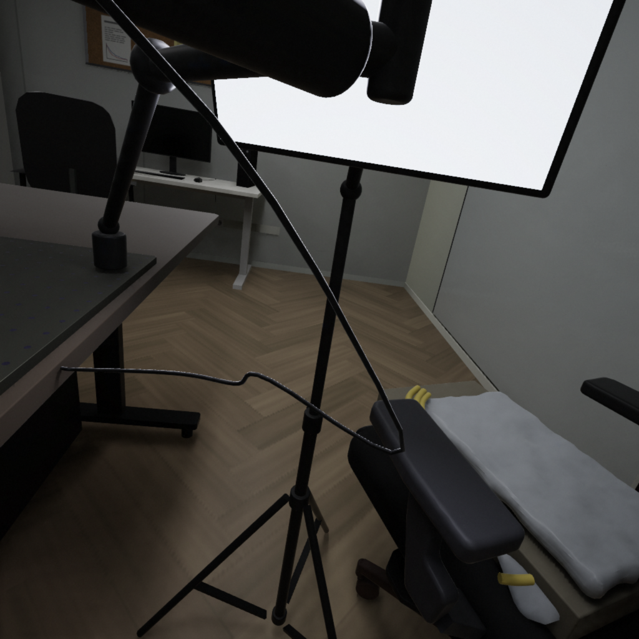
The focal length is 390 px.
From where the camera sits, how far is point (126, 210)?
1061mm

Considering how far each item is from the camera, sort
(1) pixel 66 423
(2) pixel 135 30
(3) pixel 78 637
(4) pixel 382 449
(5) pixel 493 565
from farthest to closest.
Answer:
(1) pixel 66 423 > (3) pixel 78 637 > (5) pixel 493 565 > (4) pixel 382 449 > (2) pixel 135 30

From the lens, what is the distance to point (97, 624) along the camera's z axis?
2.789ft

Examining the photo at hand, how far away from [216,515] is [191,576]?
0.183m

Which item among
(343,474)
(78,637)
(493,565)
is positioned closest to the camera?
(493,565)

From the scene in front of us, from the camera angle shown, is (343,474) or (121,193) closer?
(121,193)

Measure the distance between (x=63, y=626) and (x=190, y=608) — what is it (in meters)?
0.258

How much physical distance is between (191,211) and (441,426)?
0.947 meters

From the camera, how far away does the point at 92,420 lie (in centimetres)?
134.8

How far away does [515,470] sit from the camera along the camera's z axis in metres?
0.683

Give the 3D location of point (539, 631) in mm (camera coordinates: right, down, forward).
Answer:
(301, 427, 532)

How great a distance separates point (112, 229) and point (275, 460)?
1061 millimetres

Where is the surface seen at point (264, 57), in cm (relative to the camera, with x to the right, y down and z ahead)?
(-2.2, -10.7, 15.9)

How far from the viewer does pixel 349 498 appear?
1280 millimetres

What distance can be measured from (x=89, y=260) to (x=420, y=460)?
569mm

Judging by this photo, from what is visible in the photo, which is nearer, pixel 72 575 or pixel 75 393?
pixel 72 575

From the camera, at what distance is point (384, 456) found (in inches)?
31.93

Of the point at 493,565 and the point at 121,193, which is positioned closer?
the point at 121,193

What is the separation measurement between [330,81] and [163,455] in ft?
4.564

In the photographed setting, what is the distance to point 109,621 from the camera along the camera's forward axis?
0.859m

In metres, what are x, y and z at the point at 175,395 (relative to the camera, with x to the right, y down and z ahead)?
(-0.611, 0.323, 1.647)

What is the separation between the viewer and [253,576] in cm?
99.8

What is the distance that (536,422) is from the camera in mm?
828
